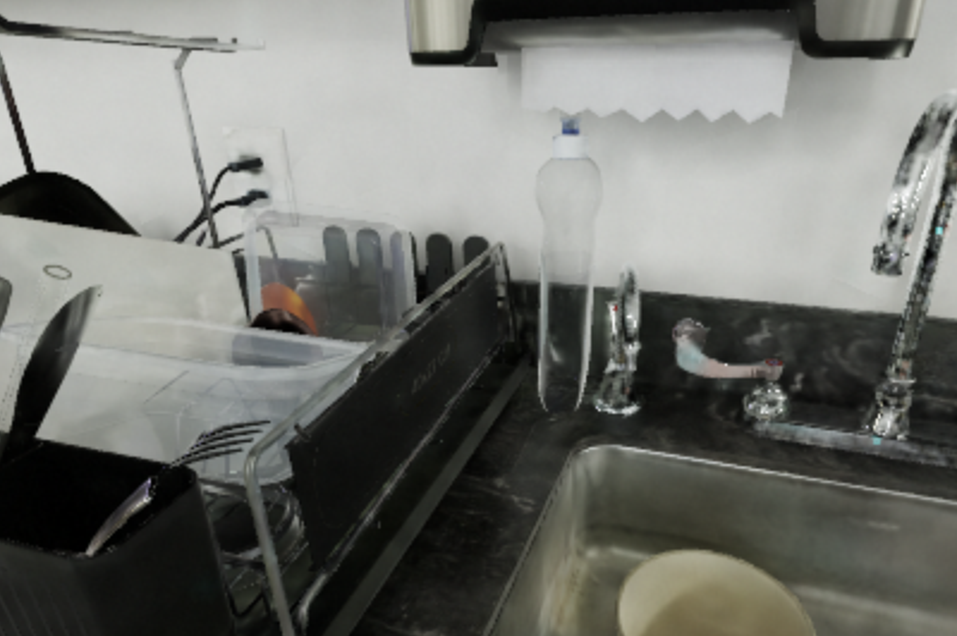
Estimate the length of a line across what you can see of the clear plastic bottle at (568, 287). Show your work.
Physical size ~ 24.1 cm
Edges: (568, 158), (568, 413)
Size in the image = 413 - 158 = 255 px
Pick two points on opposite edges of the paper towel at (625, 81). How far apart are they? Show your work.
Physical size ~ 19.3 cm
Edges: (521, 81), (786, 81)
Size in the image = 786 - 521 = 265 px
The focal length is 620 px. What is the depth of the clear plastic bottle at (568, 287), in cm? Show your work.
Distance = focal length * physical size / size in the image = 620 * 24.1 / 255 = 58.6 cm
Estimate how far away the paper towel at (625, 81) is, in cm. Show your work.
Distance = focal length * physical size / size in the image = 620 * 19.3 / 265 = 45.2 cm
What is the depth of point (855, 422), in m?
0.57
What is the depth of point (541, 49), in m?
0.47
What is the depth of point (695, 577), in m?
0.55
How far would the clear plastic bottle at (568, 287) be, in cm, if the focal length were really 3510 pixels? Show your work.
Distance = focal length * physical size / size in the image = 3510 * 24.1 / 255 = 331.7 cm
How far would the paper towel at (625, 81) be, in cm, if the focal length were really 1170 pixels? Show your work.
Distance = focal length * physical size / size in the image = 1170 * 19.3 / 265 = 85.2 cm
